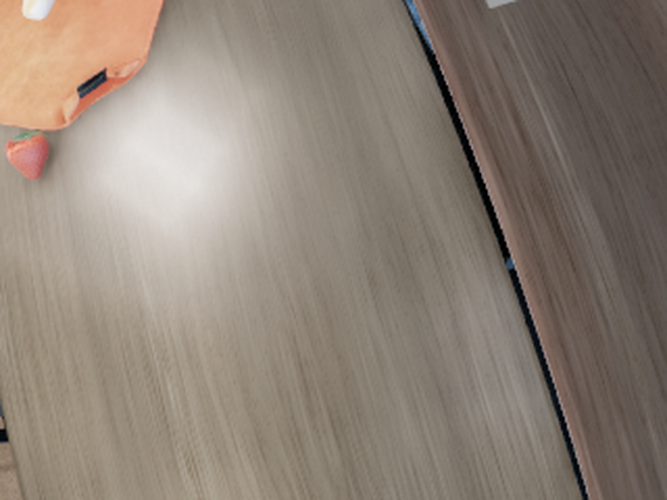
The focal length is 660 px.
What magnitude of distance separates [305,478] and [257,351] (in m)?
0.102

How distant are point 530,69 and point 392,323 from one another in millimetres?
202

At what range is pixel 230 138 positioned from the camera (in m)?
0.533

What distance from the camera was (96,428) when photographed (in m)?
0.517

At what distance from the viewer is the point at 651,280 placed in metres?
0.347

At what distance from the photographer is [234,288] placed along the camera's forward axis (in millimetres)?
508

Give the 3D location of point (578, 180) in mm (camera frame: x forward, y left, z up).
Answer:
(367, -142, 40)

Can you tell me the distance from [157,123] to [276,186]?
0.129m

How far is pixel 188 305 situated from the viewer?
1.691 ft

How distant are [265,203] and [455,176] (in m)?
0.147

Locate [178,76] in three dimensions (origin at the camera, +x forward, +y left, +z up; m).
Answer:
(0.558, 0.137, 0.152)

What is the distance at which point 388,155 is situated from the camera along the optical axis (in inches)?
19.57

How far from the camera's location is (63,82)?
1.927ft

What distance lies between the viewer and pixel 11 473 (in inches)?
54.60

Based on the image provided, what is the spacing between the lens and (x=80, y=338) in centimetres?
53.5

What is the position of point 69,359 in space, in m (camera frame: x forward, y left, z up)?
(0.534, 0.226, -0.094)

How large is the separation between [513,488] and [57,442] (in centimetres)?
37.4
